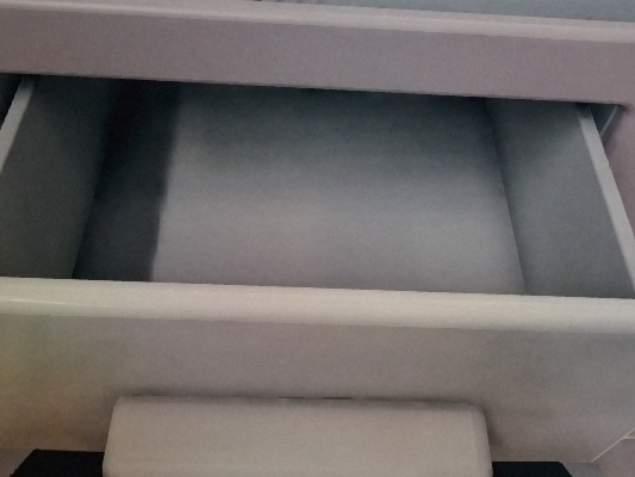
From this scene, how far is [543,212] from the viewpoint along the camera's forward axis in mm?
112

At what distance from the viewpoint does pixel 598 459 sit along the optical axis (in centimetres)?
38.8

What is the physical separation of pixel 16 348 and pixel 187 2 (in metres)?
0.047

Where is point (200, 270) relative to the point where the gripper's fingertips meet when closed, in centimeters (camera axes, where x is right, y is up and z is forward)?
(-1.9, 3.0, 3.0)

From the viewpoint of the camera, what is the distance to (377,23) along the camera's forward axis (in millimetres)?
83

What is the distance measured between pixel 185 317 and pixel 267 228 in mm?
59

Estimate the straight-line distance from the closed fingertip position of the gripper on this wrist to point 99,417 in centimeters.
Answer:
3.0

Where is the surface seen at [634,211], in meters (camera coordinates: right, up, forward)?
(0.056, 0.005, 0.113)

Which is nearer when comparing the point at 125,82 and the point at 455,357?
the point at 455,357

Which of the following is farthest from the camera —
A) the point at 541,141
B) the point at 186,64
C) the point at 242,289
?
the point at 541,141

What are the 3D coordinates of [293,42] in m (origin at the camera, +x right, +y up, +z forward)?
(-0.003, 0.026, 0.085)

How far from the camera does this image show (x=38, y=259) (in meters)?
0.101

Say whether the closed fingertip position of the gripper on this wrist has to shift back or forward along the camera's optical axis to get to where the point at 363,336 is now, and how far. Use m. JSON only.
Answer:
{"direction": "back", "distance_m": 0.019}

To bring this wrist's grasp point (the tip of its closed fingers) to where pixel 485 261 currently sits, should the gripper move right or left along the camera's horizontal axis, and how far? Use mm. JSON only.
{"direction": "right", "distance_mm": 35}

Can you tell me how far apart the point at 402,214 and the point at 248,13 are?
59 mm

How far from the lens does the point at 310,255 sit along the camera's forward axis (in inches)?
4.80

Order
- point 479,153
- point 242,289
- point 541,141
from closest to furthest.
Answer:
point 242,289, point 541,141, point 479,153

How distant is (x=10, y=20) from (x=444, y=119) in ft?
0.306

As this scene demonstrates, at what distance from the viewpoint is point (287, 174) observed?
0.133m

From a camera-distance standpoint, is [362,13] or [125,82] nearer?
[362,13]

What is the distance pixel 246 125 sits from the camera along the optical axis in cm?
14.1

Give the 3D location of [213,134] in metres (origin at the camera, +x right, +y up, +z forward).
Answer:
(-0.022, 0.023, 0.139)

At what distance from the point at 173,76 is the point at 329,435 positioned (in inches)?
2.09

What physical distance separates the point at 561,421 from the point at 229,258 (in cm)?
6.4

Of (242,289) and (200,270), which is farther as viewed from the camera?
(200,270)

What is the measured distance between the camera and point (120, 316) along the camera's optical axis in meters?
0.067

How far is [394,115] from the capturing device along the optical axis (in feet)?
0.478
